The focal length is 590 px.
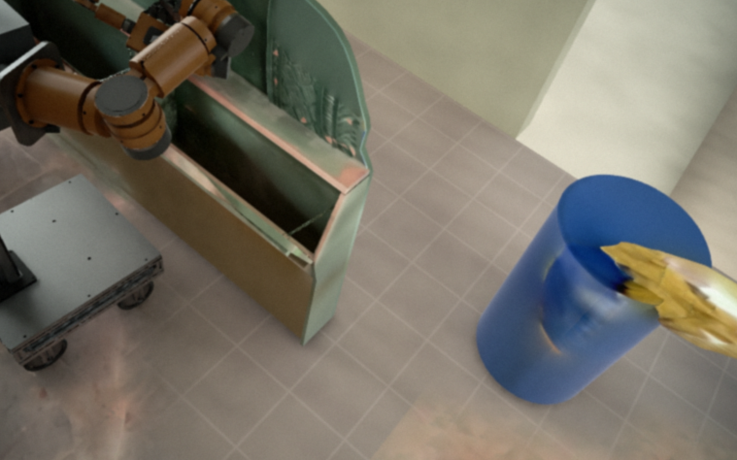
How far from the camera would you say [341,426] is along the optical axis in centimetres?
244.9

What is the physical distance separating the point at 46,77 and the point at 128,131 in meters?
0.248

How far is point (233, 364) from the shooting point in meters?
2.524

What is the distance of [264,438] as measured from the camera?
236.6 centimetres

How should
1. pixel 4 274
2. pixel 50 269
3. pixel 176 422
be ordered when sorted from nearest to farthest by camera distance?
pixel 4 274
pixel 50 269
pixel 176 422

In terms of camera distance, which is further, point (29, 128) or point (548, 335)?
point (548, 335)

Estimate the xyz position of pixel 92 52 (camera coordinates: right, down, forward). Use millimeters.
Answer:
(-1246, -800, 2690)

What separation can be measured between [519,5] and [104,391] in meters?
2.757

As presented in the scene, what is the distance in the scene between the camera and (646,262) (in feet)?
6.366

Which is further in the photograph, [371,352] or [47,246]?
[371,352]

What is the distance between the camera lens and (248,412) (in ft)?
7.918

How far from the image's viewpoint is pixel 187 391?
242.1 cm

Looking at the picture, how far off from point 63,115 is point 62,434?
141.3cm

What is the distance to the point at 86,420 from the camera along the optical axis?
2.285 metres

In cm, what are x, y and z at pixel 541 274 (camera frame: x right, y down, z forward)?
(63.5, 16.2, 218.5)

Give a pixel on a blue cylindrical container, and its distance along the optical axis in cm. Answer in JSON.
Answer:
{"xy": [561, 289], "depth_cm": 209.9}

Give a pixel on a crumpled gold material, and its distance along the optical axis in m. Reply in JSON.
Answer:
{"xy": [712, 314], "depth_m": 1.890}

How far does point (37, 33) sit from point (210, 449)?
212.3cm

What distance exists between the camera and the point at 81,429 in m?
2.263
